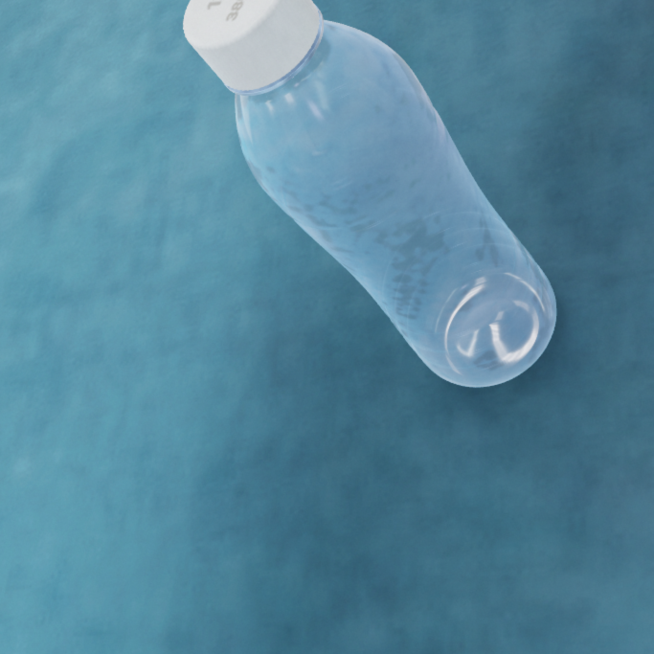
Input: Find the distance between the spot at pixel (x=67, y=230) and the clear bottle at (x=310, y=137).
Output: 32.0 cm
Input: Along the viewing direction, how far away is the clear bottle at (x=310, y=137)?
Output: 28.5 cm
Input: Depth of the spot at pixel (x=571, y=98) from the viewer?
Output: 44.7 cm
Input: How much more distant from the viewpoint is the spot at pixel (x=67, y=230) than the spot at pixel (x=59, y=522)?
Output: 10.1 cm
